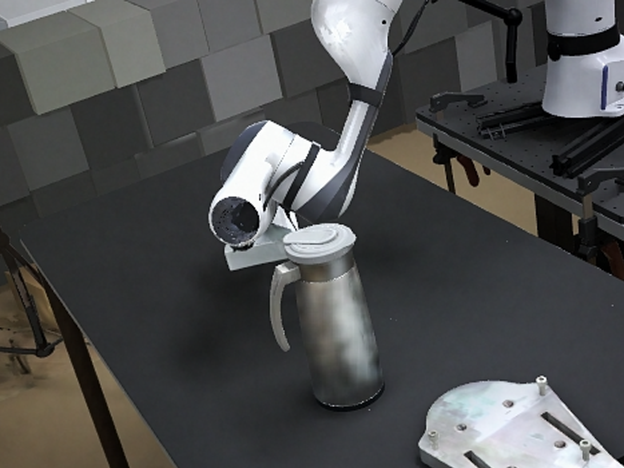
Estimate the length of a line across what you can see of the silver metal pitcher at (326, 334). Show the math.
Real size ≈ 12.0 cm
Opposite edges: (280, 346), (371, 323)
Size in the image = √((371 - 280)² + (346 - 323)²) = 94 px
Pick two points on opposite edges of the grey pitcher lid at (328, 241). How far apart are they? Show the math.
Real size ≈ 8.7 cm
Opposite edges: (285, 252), (354, 235)
Size in the image = √((354 - 285)² + (252 - 235)²) = 71 px
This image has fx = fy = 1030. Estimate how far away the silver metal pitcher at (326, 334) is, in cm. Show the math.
Distance = focal length × real size / size in the image = 1030 × 12.0 / 94 = 131.5 cm
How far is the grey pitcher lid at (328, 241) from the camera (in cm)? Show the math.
Distance = focal length × real size / size in the image = 1030 × 8.7 / 71 = 126.2 cm
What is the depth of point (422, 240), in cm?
171.6
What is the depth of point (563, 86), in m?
1.741
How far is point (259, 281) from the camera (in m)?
1.707
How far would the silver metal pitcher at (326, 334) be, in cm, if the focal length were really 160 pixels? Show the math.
Distance = focal length × real size / size in the image = 160 × 12.0 / 94 = 20.4 cm
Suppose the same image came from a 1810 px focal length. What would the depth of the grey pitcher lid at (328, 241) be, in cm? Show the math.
Distance = focal length × real size / size in the image = 1810 × 8.7 / 71 = 221.8 cm
